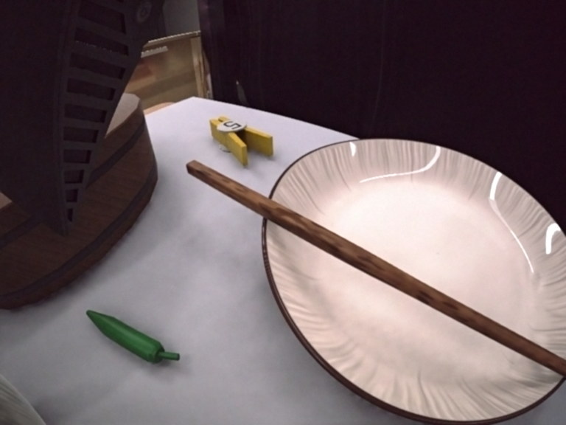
The peg at pixel 241,136 appears at a camera distance of 0.225 metres.
As for the point at 321,392 and the point at 492,181, the farther away is the point at 492,181.
As for the point at 390,153 and the chilli at pixel 107,325, the farther away is the point at 390,153.
Looking through the camera, the point at 165,173 is about 0.203 metres away.
The distance between the camera and the point at 506,353 comes out to 0.077 metres.
